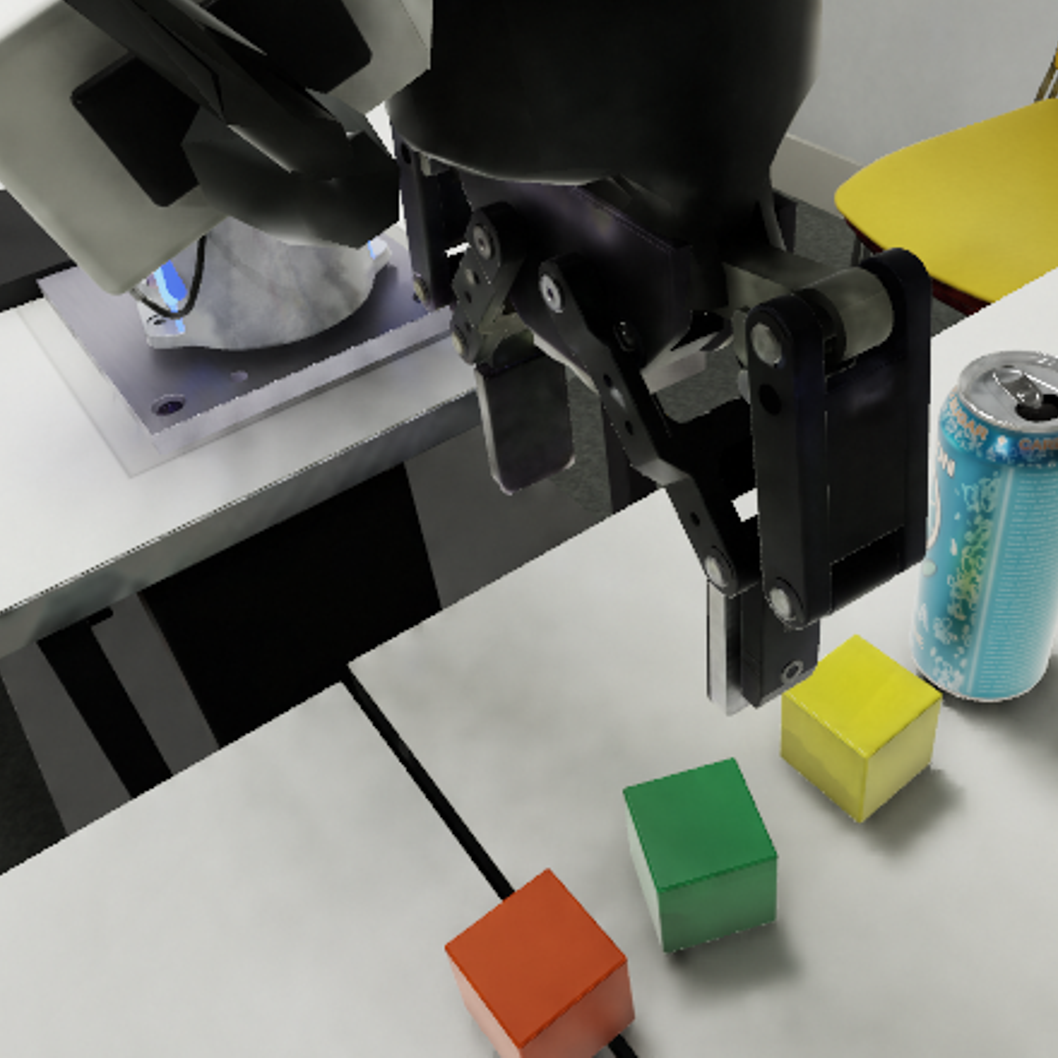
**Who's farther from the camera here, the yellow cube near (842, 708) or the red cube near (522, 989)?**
I'd go with the yellow cube.

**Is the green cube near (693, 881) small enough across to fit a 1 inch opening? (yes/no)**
no

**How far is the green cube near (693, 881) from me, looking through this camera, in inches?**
I'd say 16.9 inches.

